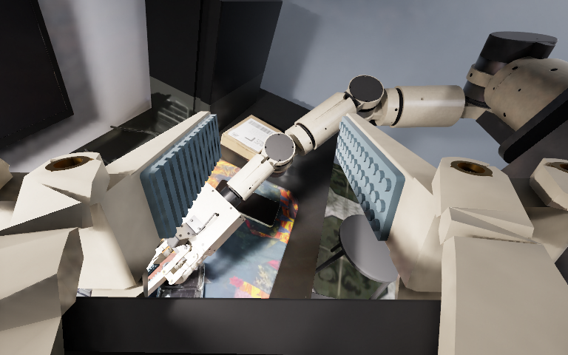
When you look at this picture and think about how far things are from the camera, which would you say is nearer, pixel (106, 81) or pixel (389, 46)? Answer: pixel (106, 81)
What is the range offset of pixel (365, 12) behind pixel (543, 325)? Answer: 147.1 centimetres
Which of pixel (165, 3) and pixel (444, 12) is the camera farther from? Answer: pixel (444, 12)
Depth of pixel (232, 1) from the viewer? Answer: 49.4 centimetres
Distance, pixel (165, 3) to pixel (106, 81)? Answer: 23.3 centimetres
